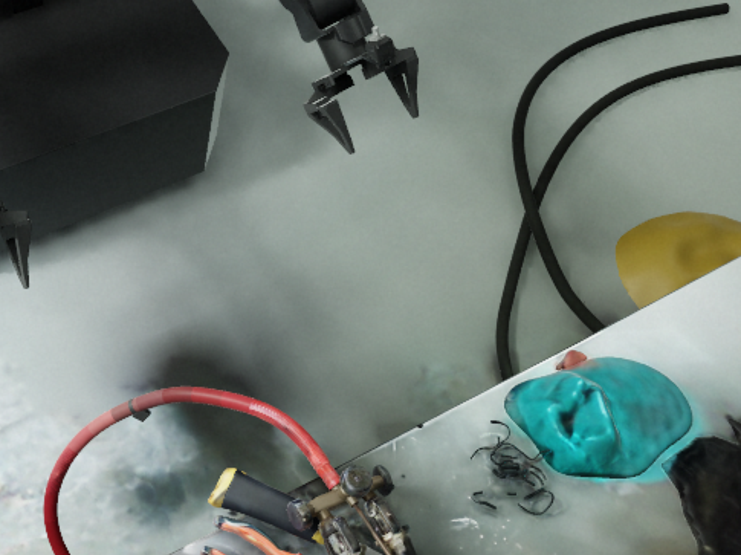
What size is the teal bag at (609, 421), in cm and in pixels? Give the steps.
Physical size ≈ 15.2 cm
Endpoints: (565, 368), (647, 467)
Size in pixels = √((647 - 565)² + (467 - 368)²) = 129 px
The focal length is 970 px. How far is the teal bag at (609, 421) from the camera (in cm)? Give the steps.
Depth = focal length × physical size / size in pixels = 970 × 15.2 / 129 = 114.3 cm
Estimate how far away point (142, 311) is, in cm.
163.1
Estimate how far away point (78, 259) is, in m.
1.65
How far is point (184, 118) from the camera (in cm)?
155.7
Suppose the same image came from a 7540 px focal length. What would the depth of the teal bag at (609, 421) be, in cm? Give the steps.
Depth = focal length × physical size / size in pixels = 7540 × 15.2 / 129 = 888.4 cm
